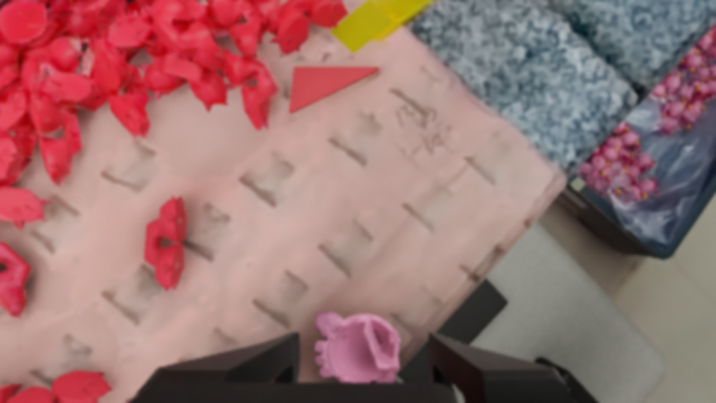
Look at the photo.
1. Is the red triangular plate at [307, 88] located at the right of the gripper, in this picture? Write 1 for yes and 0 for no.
0
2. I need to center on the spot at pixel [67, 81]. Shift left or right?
Left
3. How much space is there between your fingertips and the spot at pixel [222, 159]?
9.4 cm
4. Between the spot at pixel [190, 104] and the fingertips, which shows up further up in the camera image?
The spot at pixel [190, 104]
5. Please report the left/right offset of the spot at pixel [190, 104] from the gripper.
Left: 7.1 cm
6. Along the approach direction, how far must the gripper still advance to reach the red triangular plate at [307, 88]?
2.9 cm
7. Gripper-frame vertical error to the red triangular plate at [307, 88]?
Up: 10.0 cm
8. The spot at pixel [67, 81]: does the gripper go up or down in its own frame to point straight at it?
Up
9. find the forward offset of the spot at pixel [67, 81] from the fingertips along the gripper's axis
0.8 cm
